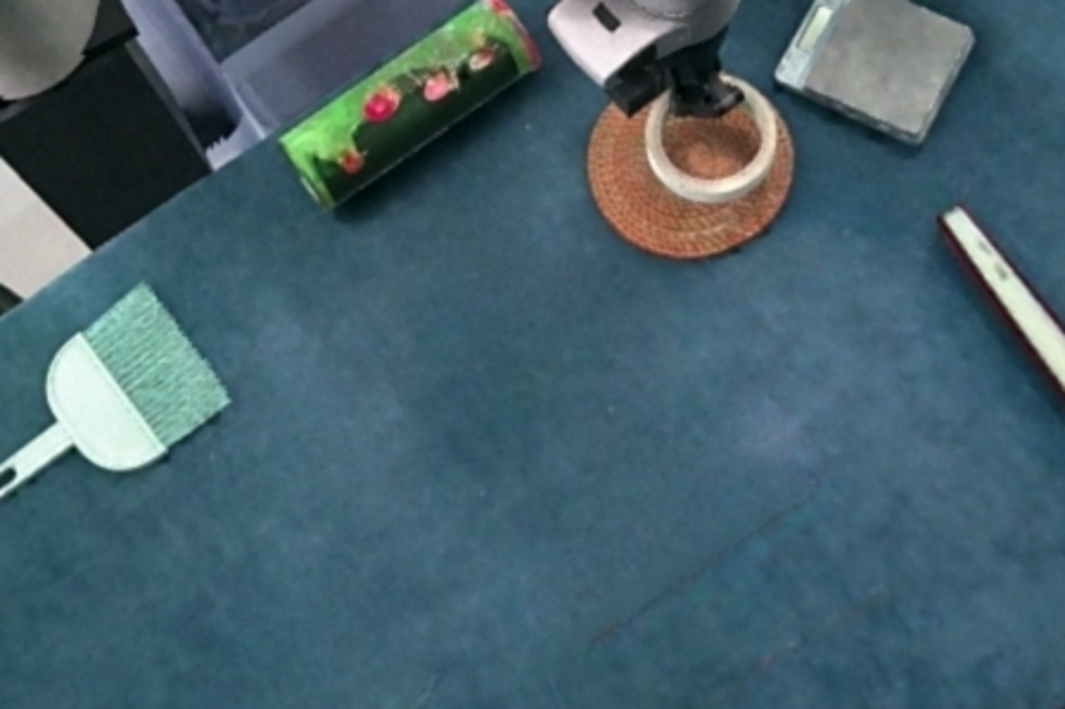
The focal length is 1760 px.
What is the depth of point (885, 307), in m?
1.34
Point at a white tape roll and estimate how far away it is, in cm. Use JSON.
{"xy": [689, 190], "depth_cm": 132.1}
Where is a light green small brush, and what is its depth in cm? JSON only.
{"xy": [122, 409], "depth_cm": 135.5}
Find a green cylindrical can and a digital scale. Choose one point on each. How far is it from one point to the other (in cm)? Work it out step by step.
Green cylindrical can: at (354, 138), depth ~ 134.2 cm
Digital scale: at (902, 41), depth ~ 137.7 cm
Gap in the image plane ~ 43.2 cm
Depth gap = 137.7 - 134.2 = 3.5 cm
Total distance = sqrt(gap in the image plane**2 + depth gap**2) = sqrt(43.2**2 + 3.5**2) = 43.3 cm
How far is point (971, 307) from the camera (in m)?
1.33
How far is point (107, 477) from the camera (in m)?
1.35
